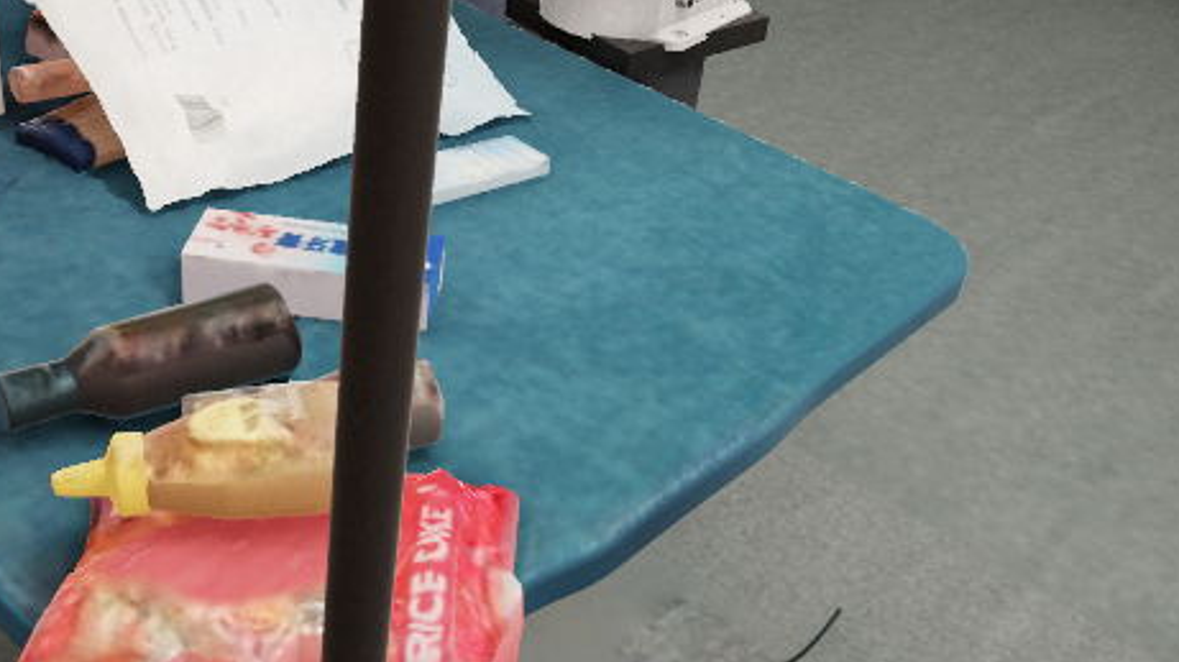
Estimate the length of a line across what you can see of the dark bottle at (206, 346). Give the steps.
Real span: about 11.9 cm
Edge pixels: (77, 382), (295, 322)
Apparent span = sqrt((295 - 77)^2 + (382 - 322)^2) = 226 px
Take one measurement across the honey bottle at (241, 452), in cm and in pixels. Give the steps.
Real span: about 5.9 cm
Edge pixels: (238, 399), (245, 518)
Apparent span = sqrt((245 - 238)^2 + (518 - 399)^2) = 119 px
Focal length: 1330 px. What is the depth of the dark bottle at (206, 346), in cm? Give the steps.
Depth = focal length * real span / apparent span = 1330 * 11.9 / 226 = 70.0 cm
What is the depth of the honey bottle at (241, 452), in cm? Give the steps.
Depth = focal length * real span / apparent span = 1330 * 5.9 / 119 = 65.9 cm
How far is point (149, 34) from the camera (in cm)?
95.8
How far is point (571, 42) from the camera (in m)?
1.254
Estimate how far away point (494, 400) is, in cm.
78.5
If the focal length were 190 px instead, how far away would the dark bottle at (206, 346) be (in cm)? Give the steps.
Depth = focal length * real span / apparent span = 190 * 11.9 / 226 = 10.0 cm
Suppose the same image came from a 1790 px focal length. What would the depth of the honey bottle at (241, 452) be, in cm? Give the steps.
Depth = focal length * real span / apparent span = 1790 * 5.9 / 119 = 88.7 cm
